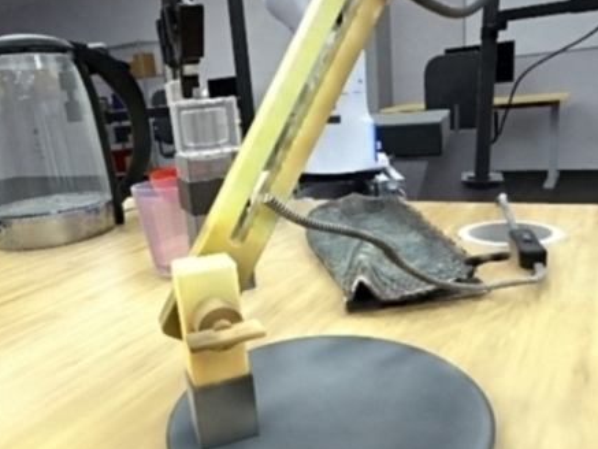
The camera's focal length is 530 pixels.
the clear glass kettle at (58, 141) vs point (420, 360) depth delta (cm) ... 33.8
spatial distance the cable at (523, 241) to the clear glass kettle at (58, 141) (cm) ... 51.1
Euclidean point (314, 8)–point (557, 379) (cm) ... 21.2
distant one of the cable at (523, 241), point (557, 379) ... cable at (523, 241)
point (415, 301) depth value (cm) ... 37.1
